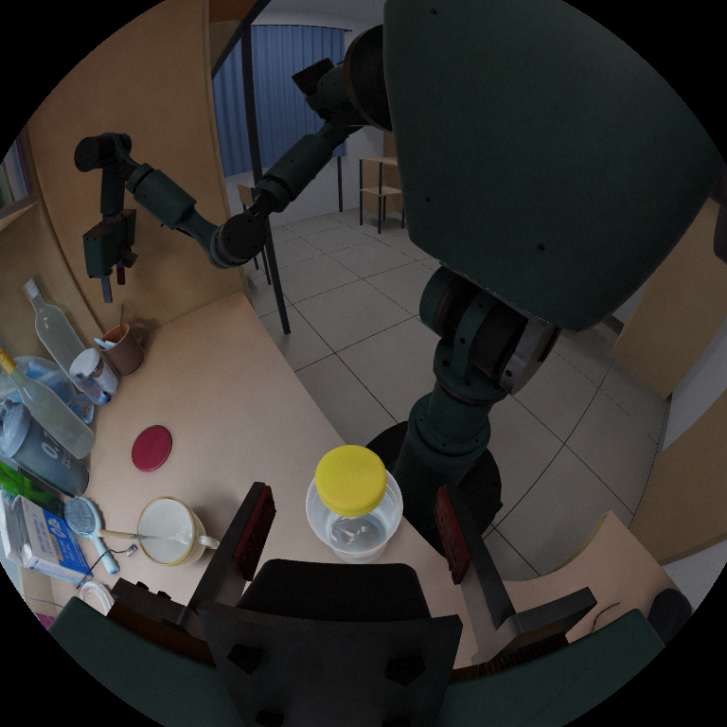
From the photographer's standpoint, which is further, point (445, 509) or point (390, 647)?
point (445, 509)

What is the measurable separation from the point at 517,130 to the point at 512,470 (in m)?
1.284

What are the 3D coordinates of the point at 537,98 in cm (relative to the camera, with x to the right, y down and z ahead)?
(10.7, -16.3, 9.7)

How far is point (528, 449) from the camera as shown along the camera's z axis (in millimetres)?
1157

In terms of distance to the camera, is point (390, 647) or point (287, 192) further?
point (287, 192)

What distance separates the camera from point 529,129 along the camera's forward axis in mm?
116

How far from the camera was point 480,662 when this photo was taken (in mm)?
44

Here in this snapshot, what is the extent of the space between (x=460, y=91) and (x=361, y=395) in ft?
4.324

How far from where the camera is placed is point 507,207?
0.165 meters

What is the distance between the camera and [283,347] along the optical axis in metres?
1.637

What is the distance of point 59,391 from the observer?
0.376 m

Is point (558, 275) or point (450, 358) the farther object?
point (450, 358)

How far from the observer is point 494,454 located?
1152 mm

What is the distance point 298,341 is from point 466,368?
1.442 meters

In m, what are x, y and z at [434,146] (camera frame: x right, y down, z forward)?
(0.059, -0.180, 0.183)

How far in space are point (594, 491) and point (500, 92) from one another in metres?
1.547

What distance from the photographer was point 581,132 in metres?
0.091
